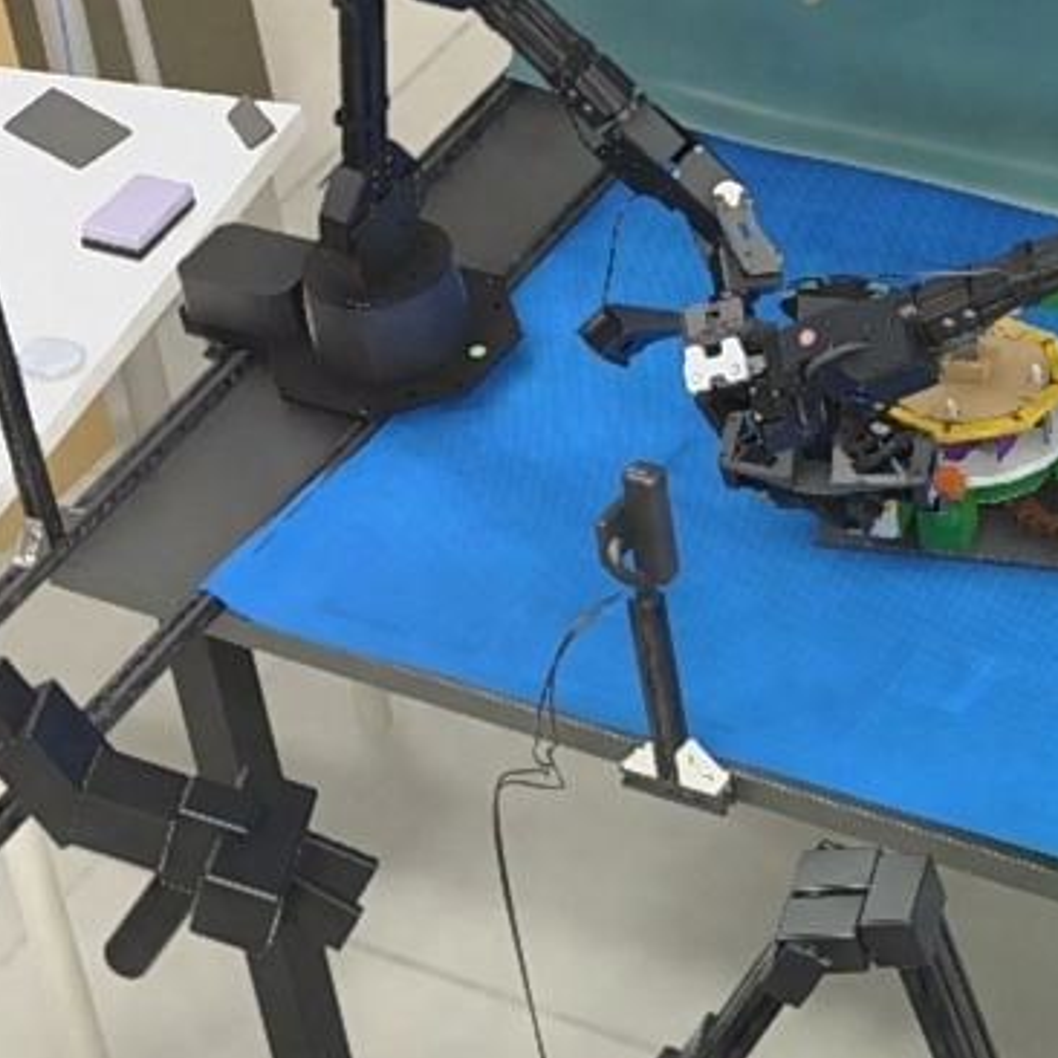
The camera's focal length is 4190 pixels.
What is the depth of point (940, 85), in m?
3.451
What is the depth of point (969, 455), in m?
3.050
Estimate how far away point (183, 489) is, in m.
3.338
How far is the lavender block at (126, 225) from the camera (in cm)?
386.1
